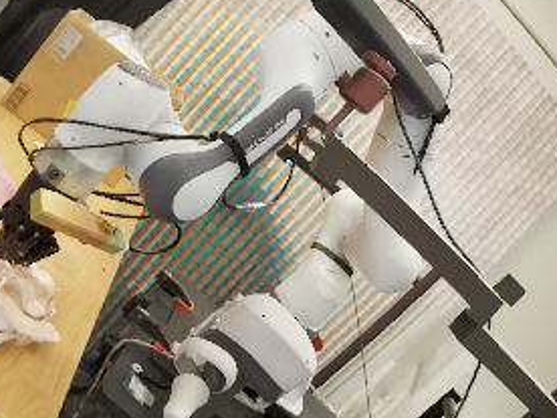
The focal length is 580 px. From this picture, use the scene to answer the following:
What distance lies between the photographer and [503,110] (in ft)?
6.681

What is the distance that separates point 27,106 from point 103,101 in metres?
0.914

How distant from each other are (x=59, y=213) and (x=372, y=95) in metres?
0.371

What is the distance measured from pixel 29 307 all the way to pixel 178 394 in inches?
9.82

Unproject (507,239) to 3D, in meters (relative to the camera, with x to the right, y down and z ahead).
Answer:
(0.891, 0.095, 2.159)

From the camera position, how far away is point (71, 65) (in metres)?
1.426

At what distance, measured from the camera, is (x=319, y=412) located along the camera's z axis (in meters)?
1.372

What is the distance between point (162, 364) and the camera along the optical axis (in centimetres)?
93.3

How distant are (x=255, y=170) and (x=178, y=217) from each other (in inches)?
53.00

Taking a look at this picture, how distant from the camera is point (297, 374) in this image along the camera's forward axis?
85.5 centimetres

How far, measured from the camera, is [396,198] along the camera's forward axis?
1.642 ft

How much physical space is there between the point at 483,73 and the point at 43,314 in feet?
5.852

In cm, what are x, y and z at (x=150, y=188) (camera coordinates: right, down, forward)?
(-15.0, -2.5, 67.7)

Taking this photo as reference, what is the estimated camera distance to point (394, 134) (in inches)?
36.93

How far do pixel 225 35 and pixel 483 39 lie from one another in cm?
90.8

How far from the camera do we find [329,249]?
106.3 cm

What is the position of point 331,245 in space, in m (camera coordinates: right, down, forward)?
(0.097, 0.065, 1.062)

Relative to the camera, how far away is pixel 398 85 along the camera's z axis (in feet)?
1.789
